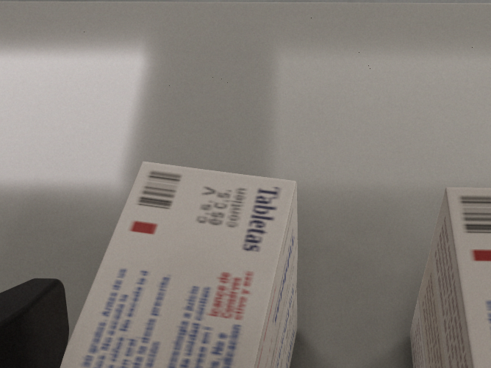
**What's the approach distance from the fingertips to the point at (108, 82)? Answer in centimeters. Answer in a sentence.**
The approach depth from the fingertips to the point at (108, 82) is about 23.5cm.

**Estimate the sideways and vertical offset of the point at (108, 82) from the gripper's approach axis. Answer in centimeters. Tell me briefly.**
Move the gripper 9.8cm to the left and 1.5cm down.

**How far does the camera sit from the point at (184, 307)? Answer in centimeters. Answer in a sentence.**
Relative to the camera, the point at (184, 307) sits at a depth of 17.1cm.

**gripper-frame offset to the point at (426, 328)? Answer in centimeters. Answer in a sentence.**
The displacement from the fingertips to the point at (426, 328) in the end-effector frame is 2.8cm to the right, 5.8cm down and 9.4cm forward.

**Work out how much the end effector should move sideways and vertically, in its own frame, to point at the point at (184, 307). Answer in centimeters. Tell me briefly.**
You'd move 3.6cm to the left and 2.8cm down.

